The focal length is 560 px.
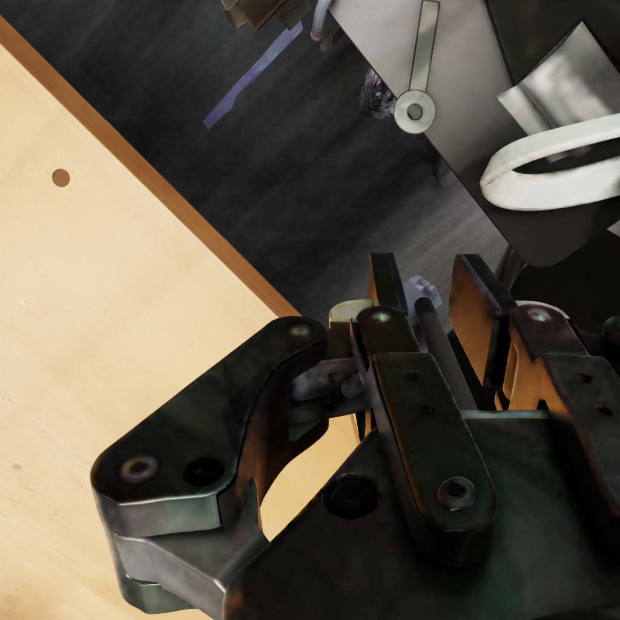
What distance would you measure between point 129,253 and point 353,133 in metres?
0.869

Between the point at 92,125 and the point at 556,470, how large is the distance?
24.1 centimetres

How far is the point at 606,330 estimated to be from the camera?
0.118 m

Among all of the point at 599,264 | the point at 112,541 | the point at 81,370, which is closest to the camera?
the point at 112,541

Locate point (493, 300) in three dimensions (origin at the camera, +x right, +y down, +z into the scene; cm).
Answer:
(4.5, -0.2, 13.8)

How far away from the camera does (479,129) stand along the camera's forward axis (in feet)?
0.837

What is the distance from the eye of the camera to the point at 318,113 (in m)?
1.052

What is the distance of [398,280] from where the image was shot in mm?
145

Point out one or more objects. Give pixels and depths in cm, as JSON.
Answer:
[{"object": "spanner", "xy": [425, 120], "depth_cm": 25.2}]

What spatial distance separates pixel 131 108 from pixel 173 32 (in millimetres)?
159

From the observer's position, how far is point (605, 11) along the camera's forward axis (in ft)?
0.757

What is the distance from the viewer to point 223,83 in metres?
1.041

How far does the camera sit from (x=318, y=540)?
0.252ft

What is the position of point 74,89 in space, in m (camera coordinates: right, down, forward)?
(-0.112, -0.104, 0.265)

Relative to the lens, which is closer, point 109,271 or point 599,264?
point 109,271

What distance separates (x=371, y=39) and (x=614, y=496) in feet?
0.731

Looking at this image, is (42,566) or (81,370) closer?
(81,370)

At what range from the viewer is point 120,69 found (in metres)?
1.041
